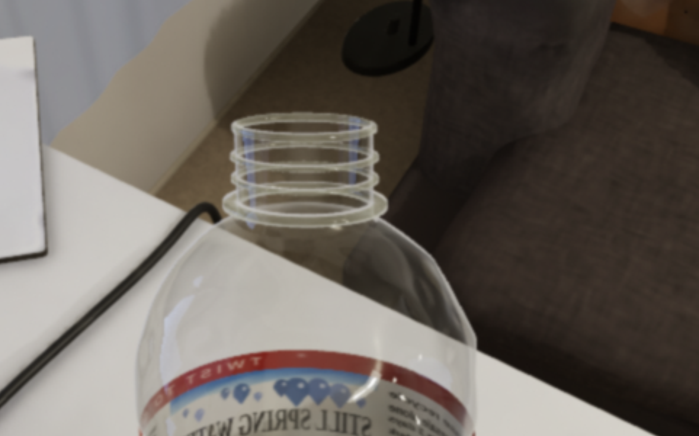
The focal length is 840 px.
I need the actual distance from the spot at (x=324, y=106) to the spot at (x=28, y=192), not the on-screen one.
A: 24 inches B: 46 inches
B
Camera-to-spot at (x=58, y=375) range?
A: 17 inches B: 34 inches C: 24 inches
A
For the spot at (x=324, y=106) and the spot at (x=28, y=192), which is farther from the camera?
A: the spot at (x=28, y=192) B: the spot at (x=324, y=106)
B
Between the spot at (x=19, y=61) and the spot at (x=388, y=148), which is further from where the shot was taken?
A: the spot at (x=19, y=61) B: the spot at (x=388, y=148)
B
